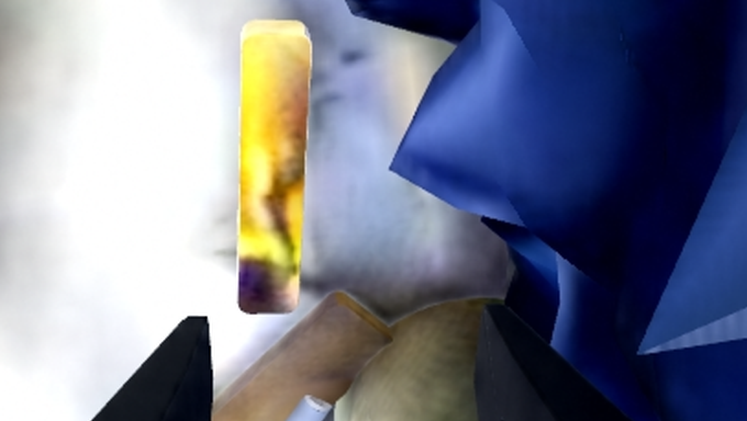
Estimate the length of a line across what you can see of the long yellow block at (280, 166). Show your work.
Real size ≈ 1.8 cm
Edges: (238, 166), (306, 167)
Size in pixels = √((306 − 238)² + (167 − 166)²) = 68 px
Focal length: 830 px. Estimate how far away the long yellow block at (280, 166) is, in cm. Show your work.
Distance = focal length × real size ÷ size in pixels = 830 × 1.8 ÷ 68 = 22.0 cm
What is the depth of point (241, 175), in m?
0.22
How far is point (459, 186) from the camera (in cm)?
11.0
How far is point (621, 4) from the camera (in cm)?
9.6
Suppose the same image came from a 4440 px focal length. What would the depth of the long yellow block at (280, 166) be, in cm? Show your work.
Distance = focal length × real size ÷ size in pixels = 4440 × 1.8 ÷ 68 = 117.5 cm
